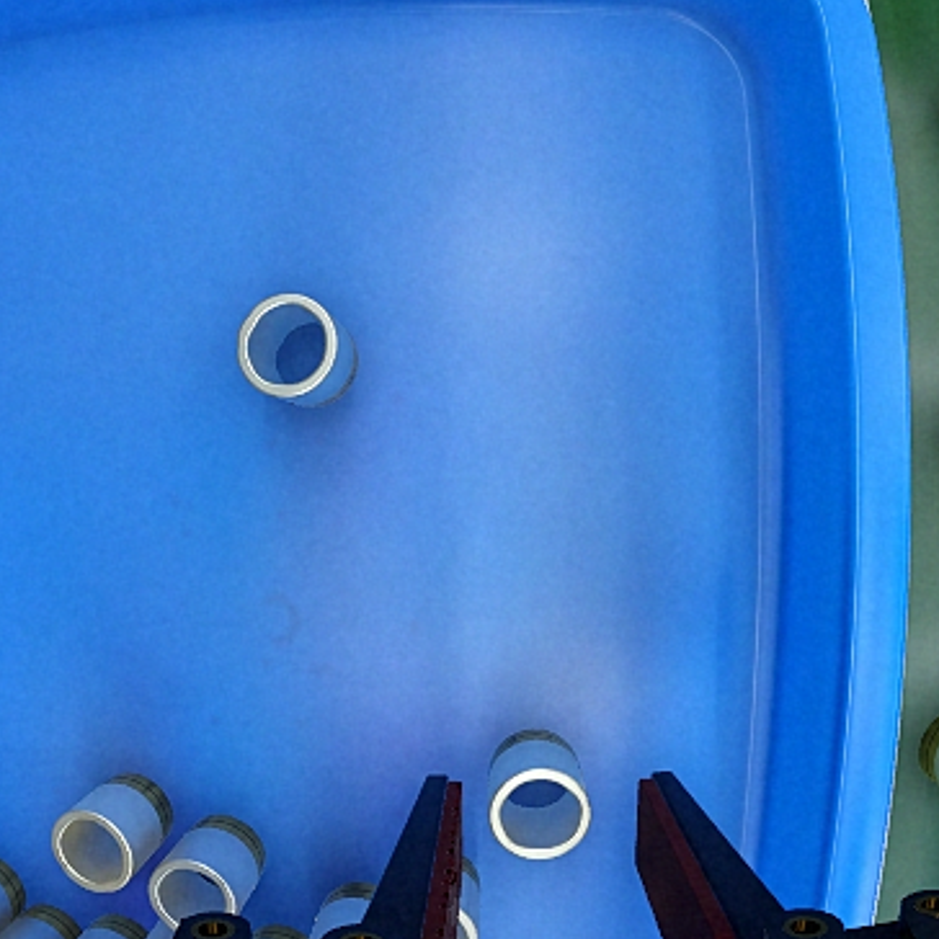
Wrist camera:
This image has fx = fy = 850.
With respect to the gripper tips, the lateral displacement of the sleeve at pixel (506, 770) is 0.4 inches left.
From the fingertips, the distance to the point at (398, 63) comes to 7.7 inches.
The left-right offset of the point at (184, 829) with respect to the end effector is 3.8 inches left.
